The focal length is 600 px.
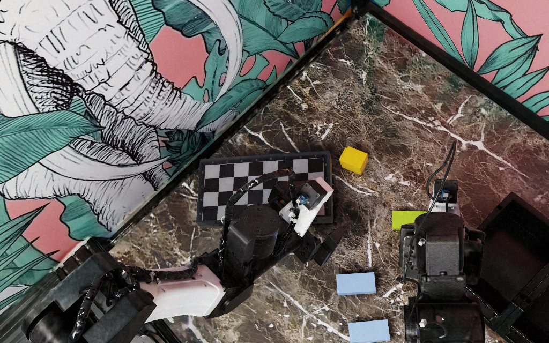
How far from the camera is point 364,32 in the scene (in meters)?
1.206

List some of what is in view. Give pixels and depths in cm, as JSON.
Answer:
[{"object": "yellow toy brick", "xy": [359, 159], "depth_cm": 106.9}]

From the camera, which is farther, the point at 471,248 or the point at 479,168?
the point at 479,168

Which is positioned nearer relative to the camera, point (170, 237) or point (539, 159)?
point (539, 159)

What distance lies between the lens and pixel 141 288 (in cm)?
66.8

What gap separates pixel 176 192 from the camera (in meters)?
1.148

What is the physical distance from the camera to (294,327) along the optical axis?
1.010m

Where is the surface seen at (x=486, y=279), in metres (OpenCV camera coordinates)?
(0.346, 0.176, 0.979)

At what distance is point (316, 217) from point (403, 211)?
0.496 feet

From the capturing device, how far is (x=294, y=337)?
1003 millimetres

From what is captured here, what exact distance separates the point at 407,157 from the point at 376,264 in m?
0.205

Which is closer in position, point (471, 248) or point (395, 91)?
point (471, 248)

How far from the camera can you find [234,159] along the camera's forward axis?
110.6 centimetres

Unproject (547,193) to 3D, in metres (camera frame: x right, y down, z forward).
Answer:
(0.463, 0.037, 1.016)

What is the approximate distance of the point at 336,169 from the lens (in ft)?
3.623

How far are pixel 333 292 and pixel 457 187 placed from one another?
33.1 centimetres

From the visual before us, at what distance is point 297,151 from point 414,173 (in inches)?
8.65

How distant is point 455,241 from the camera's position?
0.675 meters
